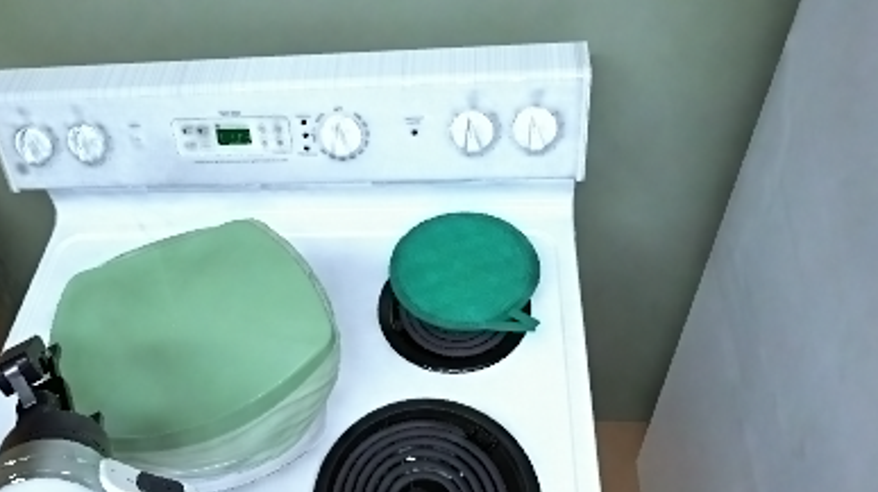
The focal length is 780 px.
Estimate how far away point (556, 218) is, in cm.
105.5
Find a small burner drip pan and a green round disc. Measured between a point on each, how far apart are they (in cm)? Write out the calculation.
Small burner drip pan: at (452, 363), depth ≈ 93.8 cm
Green round disc: at (463, 248), depth ≈ 102.6 cm
Offset across the image ≈ 14.1 cm
Depth offset = 102.6 - 93.8 = 8.8 cm
Total distance = √(offset across the image² + depth offset²) = √(14.1² + 8.8²) = 16.6 cm
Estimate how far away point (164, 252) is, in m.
0.80
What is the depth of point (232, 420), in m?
0.72
